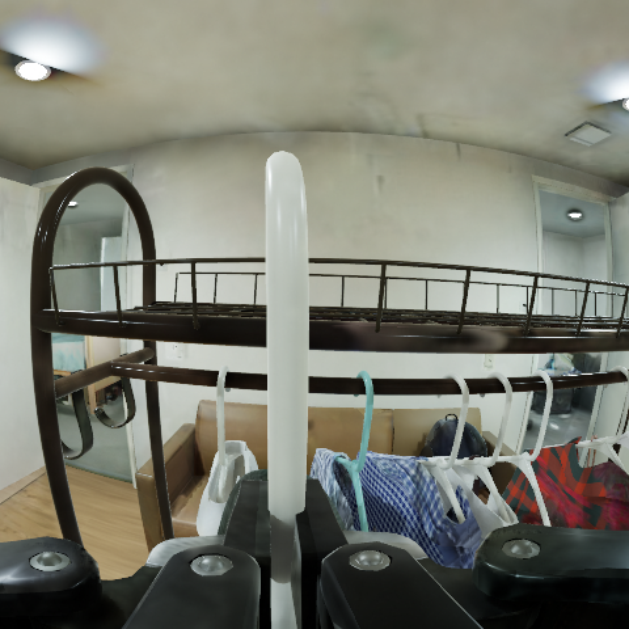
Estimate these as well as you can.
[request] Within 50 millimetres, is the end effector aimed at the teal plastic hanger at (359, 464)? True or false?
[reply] False.
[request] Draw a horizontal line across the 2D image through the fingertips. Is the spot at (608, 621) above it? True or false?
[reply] False.
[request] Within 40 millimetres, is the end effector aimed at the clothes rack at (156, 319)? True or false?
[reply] False.
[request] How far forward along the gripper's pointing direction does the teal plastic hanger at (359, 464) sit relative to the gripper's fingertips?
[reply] Around 231 millimetres to go.
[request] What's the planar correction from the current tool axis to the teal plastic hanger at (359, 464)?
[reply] It's 83 millimetres to the right and 59 millimetres down.
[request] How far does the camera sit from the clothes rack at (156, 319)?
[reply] It's about 212 millimetres away.
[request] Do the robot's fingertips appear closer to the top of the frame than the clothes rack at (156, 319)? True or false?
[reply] False.
